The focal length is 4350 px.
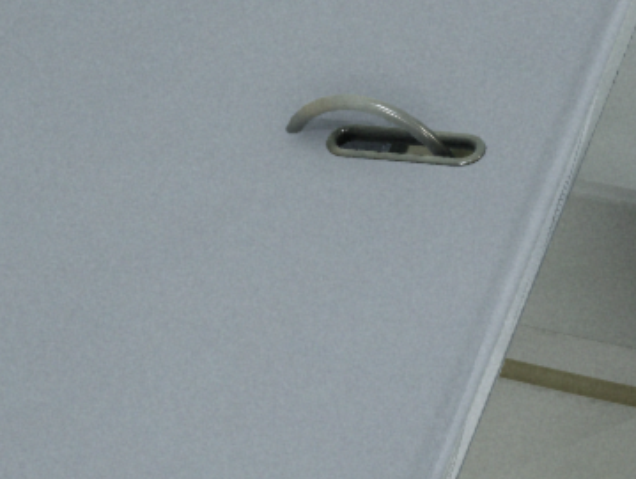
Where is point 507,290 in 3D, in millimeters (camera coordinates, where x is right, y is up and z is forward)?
(44, -12, 1000)

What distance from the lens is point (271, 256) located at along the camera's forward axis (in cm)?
102.2

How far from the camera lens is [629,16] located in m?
1.108

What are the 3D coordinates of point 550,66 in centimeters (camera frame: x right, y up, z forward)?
(5.7, 4.2, 106.0)

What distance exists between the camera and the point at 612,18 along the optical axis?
1069mm

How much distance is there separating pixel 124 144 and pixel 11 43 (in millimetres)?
58

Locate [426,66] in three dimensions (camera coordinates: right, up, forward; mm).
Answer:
(26, 42, 1067)

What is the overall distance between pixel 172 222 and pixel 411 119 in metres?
0.062

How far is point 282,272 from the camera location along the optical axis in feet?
3.338

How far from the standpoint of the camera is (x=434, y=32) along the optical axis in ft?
3.531

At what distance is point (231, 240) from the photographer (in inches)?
40.53

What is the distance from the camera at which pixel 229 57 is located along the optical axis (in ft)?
3.554

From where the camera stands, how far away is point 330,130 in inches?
41.51

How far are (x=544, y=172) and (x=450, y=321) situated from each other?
0.179 feet

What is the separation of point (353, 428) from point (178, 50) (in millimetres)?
153

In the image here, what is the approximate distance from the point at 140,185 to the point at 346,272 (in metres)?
0.066

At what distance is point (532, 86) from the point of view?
3.462 feet

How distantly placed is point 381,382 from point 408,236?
0.050 meters
